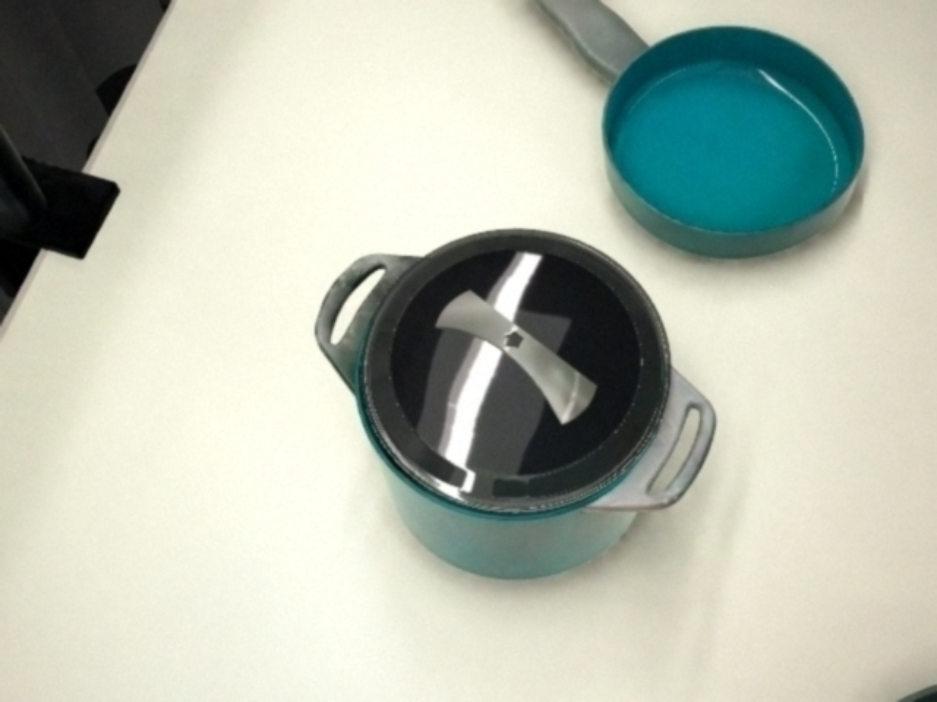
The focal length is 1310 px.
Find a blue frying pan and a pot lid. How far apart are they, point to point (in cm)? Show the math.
Blue frying pan: pixel (707, 145), depth ≈ 60.8 cm
Pot lid: pixel (466, 370), depth ≈ 46.2 cm
Offset across the image ≈ 15.2 cm
Depth offset = 60.8 - 46.2 = 14.6 cm
Total distance = √(offset across the image² + depth offset²) = √(15.2² + 14.6²) = 21.1 cm
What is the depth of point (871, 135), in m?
0.609
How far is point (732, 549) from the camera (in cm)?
52.3
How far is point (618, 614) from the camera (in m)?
0.513
